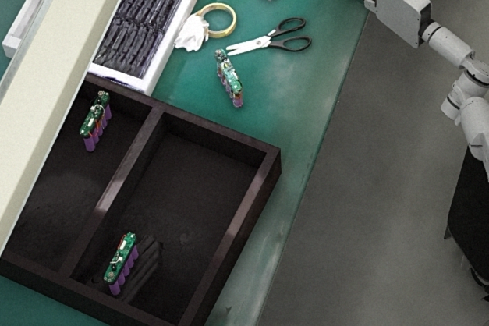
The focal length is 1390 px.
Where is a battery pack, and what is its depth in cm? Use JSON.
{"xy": [127, 248], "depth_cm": 281.8}
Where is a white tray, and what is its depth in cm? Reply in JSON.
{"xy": [144, 84], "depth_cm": 308.6}
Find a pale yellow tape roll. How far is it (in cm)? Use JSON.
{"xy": [216, 5], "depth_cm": 323.7}
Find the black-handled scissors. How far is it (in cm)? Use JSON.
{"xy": [247, 47], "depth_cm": 317.9}
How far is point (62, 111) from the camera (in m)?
1.796
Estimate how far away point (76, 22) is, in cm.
183.1
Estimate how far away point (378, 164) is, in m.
3.844
